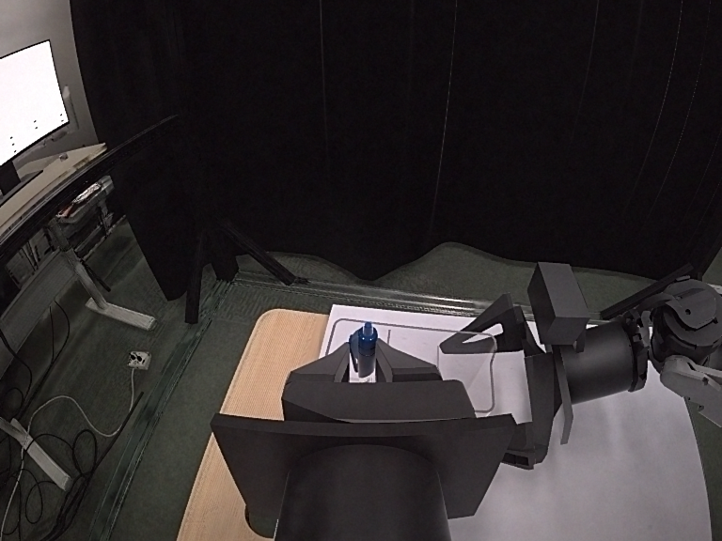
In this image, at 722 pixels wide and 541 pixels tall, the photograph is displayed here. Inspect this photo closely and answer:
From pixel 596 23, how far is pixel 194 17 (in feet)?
4.389

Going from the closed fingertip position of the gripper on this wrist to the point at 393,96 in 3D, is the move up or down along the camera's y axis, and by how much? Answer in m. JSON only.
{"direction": "up", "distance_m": 0.538}

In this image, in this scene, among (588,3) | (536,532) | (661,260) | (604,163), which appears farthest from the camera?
(661,260)

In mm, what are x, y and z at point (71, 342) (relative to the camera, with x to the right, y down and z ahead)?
(-1353, 337, 1039)

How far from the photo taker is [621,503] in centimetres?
18.3

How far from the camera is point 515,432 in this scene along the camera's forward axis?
170 millimetres

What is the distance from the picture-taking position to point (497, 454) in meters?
0.094

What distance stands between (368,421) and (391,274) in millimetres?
1280

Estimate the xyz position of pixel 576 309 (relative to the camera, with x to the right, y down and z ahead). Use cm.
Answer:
(11.3, 2.0, 14.0)

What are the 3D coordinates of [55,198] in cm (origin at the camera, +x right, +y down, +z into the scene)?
(-66.8, -15.7, 46.1)

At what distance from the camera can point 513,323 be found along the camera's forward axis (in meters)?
0.248

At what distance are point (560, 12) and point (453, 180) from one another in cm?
80.0

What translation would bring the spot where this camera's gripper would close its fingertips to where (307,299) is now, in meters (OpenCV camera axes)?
(-0.214, 0.066, 1.074)

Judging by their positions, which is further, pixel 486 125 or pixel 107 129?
pixel 486 125

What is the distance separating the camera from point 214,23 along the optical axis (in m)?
0.726

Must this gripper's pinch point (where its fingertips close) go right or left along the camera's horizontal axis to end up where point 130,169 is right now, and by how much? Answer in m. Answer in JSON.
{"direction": "left", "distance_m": 0.736}

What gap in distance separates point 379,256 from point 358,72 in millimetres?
660

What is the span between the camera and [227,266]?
4.159ft

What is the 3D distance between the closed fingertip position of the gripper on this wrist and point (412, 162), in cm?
95.0

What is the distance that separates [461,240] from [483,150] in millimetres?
460

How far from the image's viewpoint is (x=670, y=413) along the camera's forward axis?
0.786 ft

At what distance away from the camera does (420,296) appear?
1251 mm

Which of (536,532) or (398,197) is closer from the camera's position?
(536,532)

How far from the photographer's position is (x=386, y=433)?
0.090m

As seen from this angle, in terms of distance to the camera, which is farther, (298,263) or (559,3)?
(298,263)

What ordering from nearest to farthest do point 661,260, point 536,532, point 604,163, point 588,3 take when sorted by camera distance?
1. point 536,532
2. point 588,3
3. point 604,163
4. point 661,260

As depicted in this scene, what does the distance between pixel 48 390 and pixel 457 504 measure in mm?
1634
